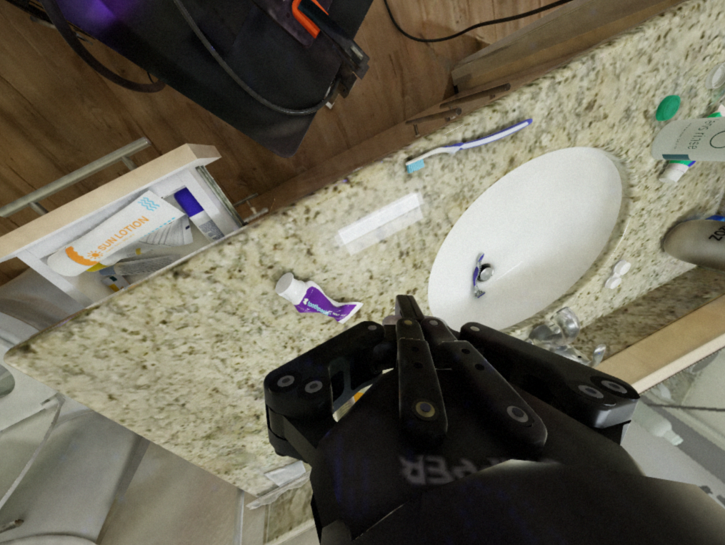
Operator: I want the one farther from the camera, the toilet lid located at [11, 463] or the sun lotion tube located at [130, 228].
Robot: the toilet lid
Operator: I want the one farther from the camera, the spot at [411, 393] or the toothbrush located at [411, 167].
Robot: the toothbrush located at [411, 167]
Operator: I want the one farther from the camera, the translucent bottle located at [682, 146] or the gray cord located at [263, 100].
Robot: the translucent bottle
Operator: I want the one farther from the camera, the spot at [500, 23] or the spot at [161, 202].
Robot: the spot at [500, 23]
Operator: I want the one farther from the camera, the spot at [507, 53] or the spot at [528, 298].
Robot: the spot at [507, 53]
